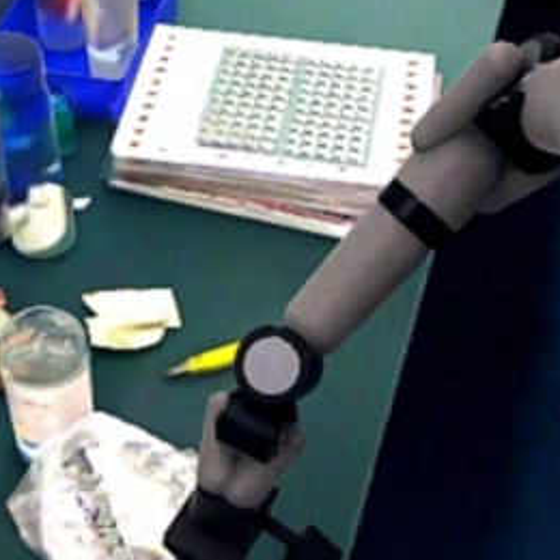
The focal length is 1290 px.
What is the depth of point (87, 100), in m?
1.677
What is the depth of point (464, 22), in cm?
193.3
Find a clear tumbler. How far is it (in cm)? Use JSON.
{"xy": [106, 33], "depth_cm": 168.6}
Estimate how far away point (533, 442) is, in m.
2.353
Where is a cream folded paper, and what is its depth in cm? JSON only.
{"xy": [119, 330], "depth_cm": 140.5}
